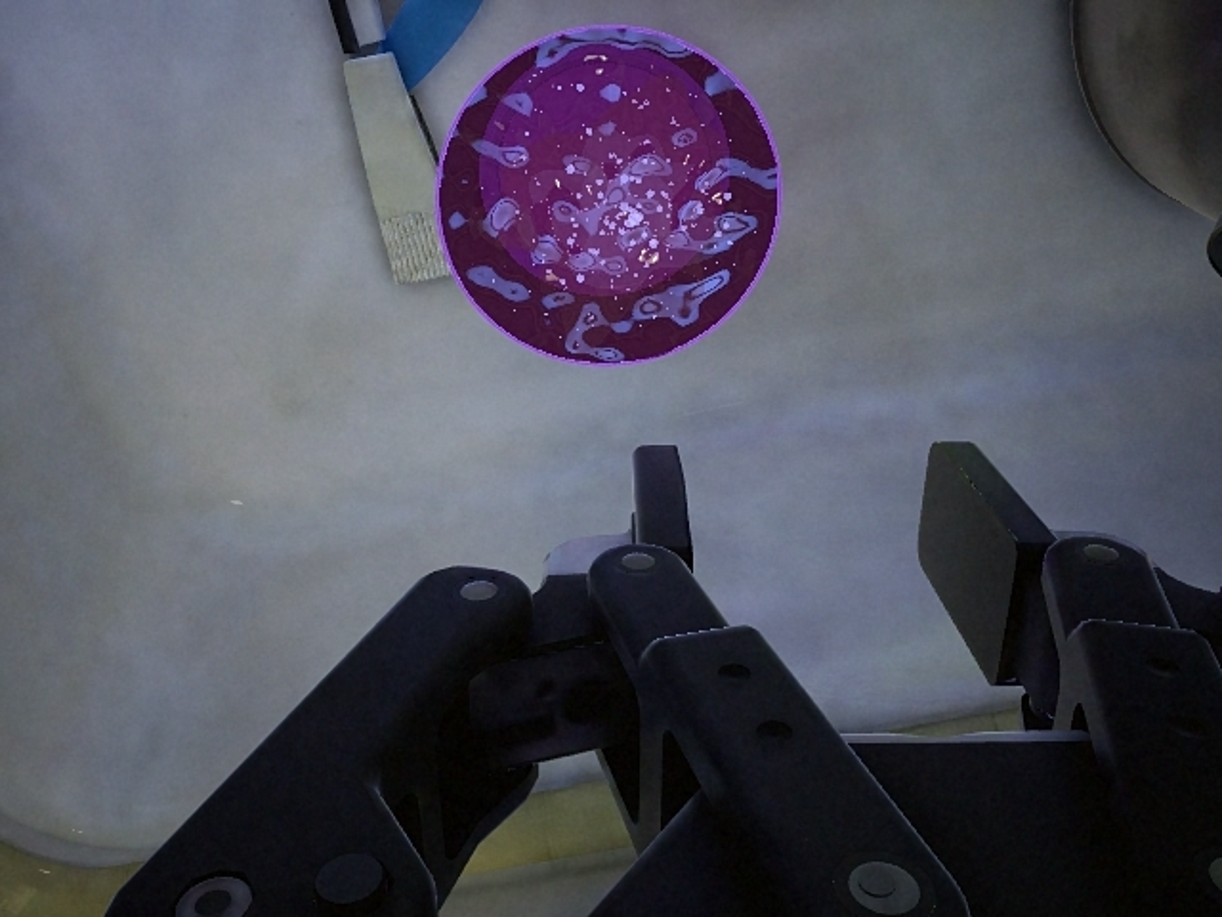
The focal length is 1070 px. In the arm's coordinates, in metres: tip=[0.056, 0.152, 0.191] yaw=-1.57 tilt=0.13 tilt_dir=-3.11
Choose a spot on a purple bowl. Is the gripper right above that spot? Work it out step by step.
Purple bowl: at (592, 199)
Going straight down, the gripper lands at: (685, 146)
Offset right in the image ≈ -0.032 m
Offset up in the image ≈ -0.018 m
Image right, in the arm's axes = (cos(yaw), sin(yaw)) = (cos(-1.57), sin(-1.57)) = (0.001, -1.000)
Image up, in the arm's axes = (-sin(yaw), cos(yaw)) = (1.000, 0.001)
Move = offset right × image right + offset up × image up = -0.032 × (0.001, -1.000) + (-0.018) × (1.000, 0.001) = (-0.018, 0.032) m
New position = tip + move = (0.056, 0.152) + (-0.018, 0.032) = (0.038, 0.184) m
Length of the move = √((-0.018)² + 0.032²) = 0.037 m
Lined up (within 0.02 m)? 0.037 ≥ 0.02, so no
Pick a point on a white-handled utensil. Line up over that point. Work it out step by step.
White-handled utensil: at (396, 169)
Going straight down, the gripper lands at: (685, 146)
Offset right in the image ≈ -0.106 m
Offset up in the image ≈ -0.016 m
Image right, in the arm's axes = (cos(yaw), sin(yaw)) = (cos(-1.57), sin(-1.57)) = (0.001, -1.000)
Image up, in the arm's axes = (-sin(yaw), cos(yaw)) = (1.000, 0.001)
Move = offset right × image right + offset up × image up = -0.106 × (0.001, -1.000) + (-0.016) × (1.000, 0.001) = (-0.016, 0.106) m
New position = tip + move = (0.056, 0.152) + (-0.016, 0.106) = (0.040, 0.258) m
Length of the move = √((-0.016)² + 0.106²) = 0.107 m
Lined up already (within 0.02 m)? 0.107 ≥ 0.02, so no
